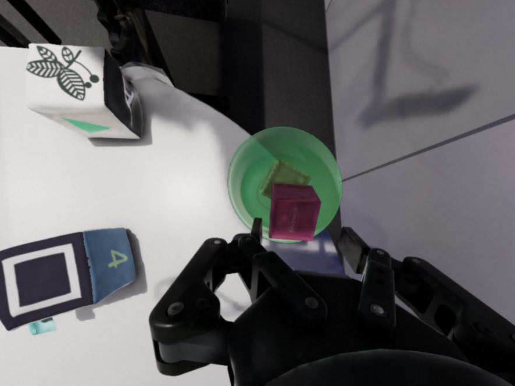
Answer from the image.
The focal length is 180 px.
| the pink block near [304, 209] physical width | 5 cm |
